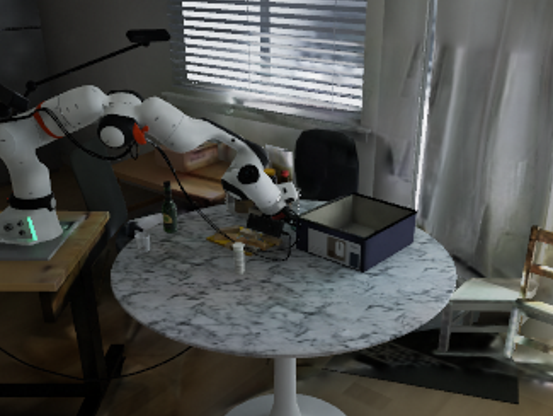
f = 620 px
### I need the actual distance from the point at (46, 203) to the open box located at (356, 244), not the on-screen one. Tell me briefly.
Straight line: 0.99 m.

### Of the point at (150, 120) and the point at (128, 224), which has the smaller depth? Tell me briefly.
The point at (150, 120) is the nearer one.

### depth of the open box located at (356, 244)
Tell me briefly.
That's 1.80 m.

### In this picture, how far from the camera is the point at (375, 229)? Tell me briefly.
I'd estimate 2.12 m.

